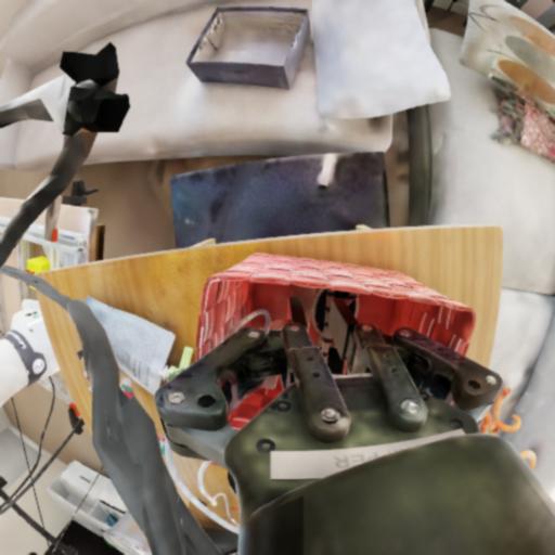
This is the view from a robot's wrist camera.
| the spot at (179,129) depth from viewpoint | 76 centimetres. |
| the white charging cable seen at (184,489) compared to the open box seen at (235,39), nearer | The white charging cable. |
| camera-to-spot at (470,235) distance | 18 centimetres. |
